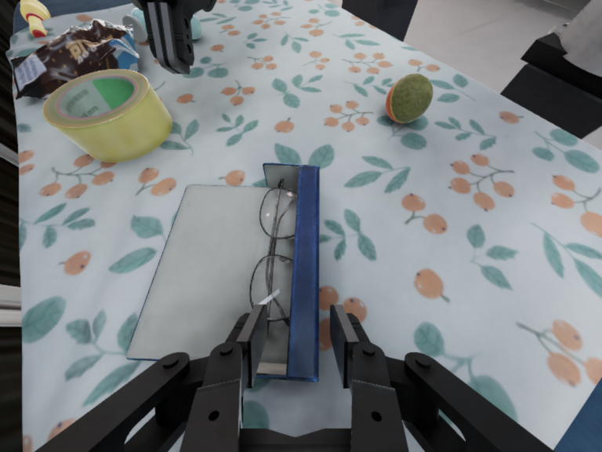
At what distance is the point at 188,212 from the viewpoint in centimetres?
20.0

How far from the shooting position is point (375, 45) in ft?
1.154

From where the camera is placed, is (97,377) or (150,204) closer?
(97,377)

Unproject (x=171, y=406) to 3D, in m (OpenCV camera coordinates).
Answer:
(-0.045, 0.063, 0.069)

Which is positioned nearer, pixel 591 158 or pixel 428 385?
pixel 428 385

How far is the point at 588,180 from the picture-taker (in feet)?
0.717

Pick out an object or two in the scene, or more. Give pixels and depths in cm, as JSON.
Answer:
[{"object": "yellow tape roll", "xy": [137, 122], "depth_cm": 21.3}, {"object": "yellow rubber chicken", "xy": [32, 13], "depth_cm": 36.4}]

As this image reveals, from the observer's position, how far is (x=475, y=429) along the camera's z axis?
0.052m

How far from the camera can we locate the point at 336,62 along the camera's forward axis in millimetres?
327

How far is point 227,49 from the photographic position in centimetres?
34.6

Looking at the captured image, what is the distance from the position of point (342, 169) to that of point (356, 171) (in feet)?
0.050

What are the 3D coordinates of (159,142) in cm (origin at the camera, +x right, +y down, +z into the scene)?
(-17.3, -10.2, 24.2)

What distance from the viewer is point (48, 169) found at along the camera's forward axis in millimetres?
229

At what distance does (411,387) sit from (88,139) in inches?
12.73

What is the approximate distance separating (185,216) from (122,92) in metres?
0.195

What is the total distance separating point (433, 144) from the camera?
243 millimetres

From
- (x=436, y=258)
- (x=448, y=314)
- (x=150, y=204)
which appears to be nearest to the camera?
(x=448, y=314)

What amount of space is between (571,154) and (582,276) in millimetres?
161
